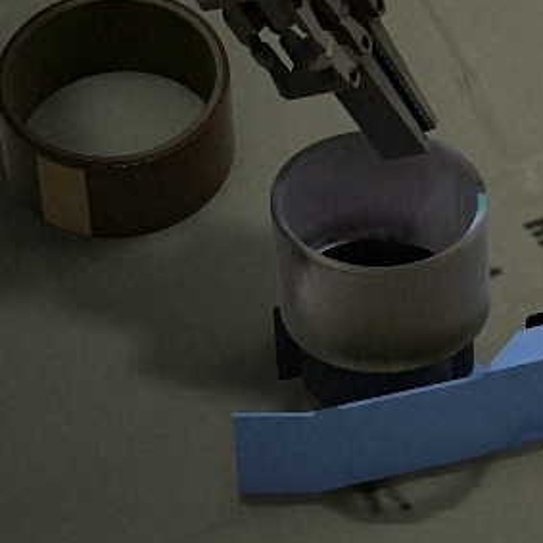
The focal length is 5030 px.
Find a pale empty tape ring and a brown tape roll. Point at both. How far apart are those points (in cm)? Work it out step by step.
Pale empty tape ring: pixel (306, 208), depth ≈ 200.7 cm
Brown tape roll: pixel (202, 154), depth ≈ 211.8 cm
Difference across the image ≈ 5.6 cm
Depth difference = 211.8 − 200.7 = 11.1 cm
Straight-line distance = √(difference across the image² + depth difference²) = √(5.6² + 11.1²) = 12.4 cm
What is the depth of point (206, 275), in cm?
211.9
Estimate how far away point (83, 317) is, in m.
2.103
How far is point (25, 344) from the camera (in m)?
2.093
